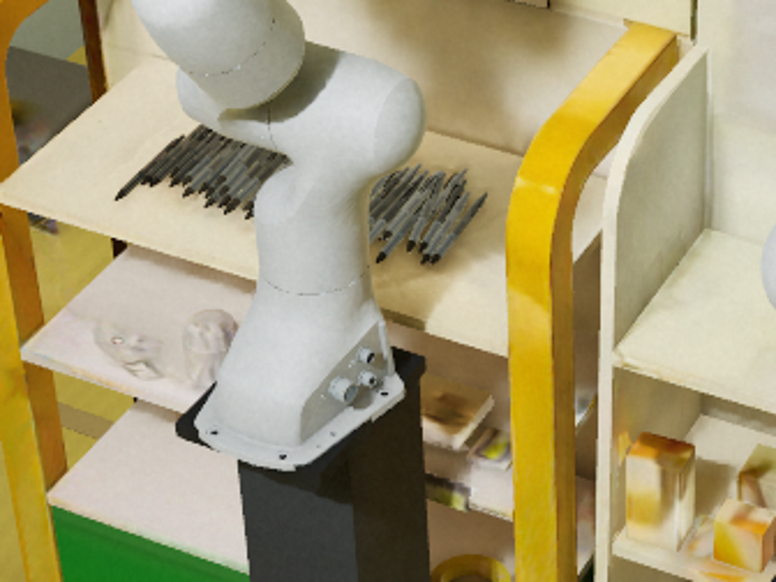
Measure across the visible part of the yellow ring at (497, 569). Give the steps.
True size ≈ 8.5 cm
Opposite edges: (434, 568), (505, 568)
Size in pixels = 505 − 434 = 71 px
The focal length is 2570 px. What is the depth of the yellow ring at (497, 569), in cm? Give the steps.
Distance from the camera = focal length × true size ÷ size in pixels = 2570 × 8.5 ÷ 71 = 307.7 cm
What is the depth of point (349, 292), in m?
2.527
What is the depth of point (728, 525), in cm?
278.6
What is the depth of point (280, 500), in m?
2.663
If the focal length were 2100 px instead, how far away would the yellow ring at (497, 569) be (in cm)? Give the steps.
Distance from the camera = focal length × true size ÷ size in pixels = 2100 × 8.5 ÷ 71 = 251.4 cm
